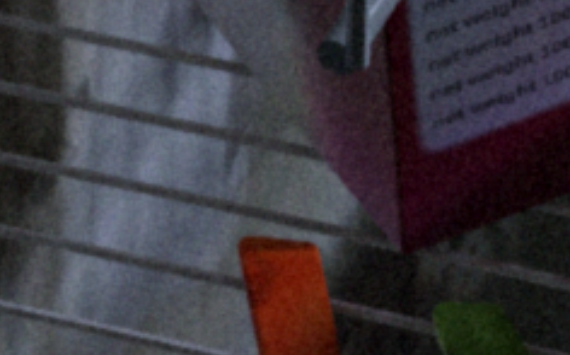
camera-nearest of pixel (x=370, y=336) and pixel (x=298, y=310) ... pixel (x=298, y=310)
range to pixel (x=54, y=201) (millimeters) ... 1344
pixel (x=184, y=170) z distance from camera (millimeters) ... 1460
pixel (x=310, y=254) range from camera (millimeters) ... 947
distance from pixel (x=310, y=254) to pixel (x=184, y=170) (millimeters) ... 515
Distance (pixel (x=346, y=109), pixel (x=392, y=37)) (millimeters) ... 49
